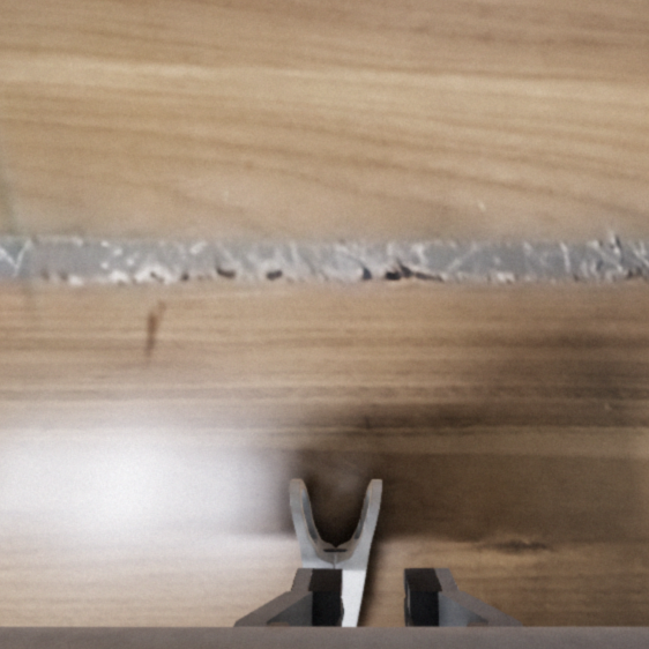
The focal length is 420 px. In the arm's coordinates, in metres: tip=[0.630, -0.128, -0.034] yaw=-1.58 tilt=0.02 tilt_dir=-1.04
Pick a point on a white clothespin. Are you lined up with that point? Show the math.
White clothespin: pixel (362, 541)
Going straight down, the gripper lands at: (368, 545)
Offset right in the image ≈ -0.003 m
Offset up in the image ≈ 0.009 m
Image right, in the arm's axes = (cos(yaw), sin(yaw)) = (cos(-1.58), sin(-1.58)) = (-0.009, -1.000)
Image up, in the arm's axes = (-sin(yaw), cos(yaw)) = (1.000, -0.009)
Move = offset right * image right + offset up * image up = -0.003 * (-0.009, -1.000) + 0.009 * (1.000, -0.009) = (0.009, 0.003) m
Target = tip + move = (0.630, -0.128) + (0.009, 0.003) = (0.639, -0.125) m
Length of the move = sqrt(0.009^2 + 0.003^2) = 0.009 m
Lined up (within 0.02 m)? 0.009 < 0.02, so yes
